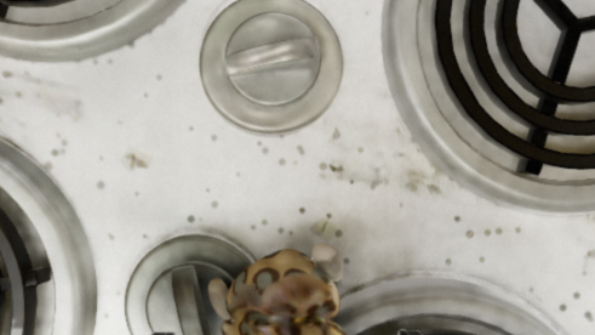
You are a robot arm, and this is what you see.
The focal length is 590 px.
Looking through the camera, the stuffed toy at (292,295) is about 7 in away.
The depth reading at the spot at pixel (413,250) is 9 in.
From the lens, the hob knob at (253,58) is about 8 in away.
